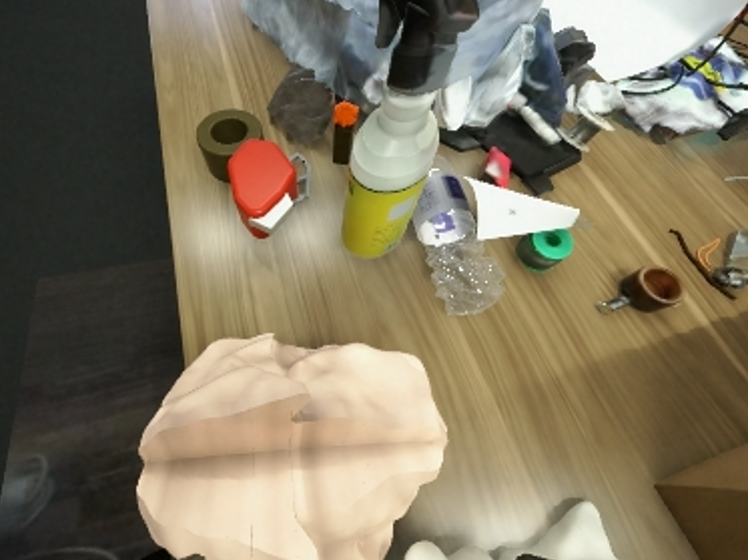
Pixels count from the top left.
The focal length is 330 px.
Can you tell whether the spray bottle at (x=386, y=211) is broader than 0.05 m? Yes
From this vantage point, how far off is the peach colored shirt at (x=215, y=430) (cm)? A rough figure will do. It's roughly 20 cm from the lens.
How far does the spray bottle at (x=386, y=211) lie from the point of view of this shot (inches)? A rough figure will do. 12 in from the camera.
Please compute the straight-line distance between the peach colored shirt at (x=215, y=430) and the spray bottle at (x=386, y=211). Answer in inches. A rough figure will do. About 9 in apart.
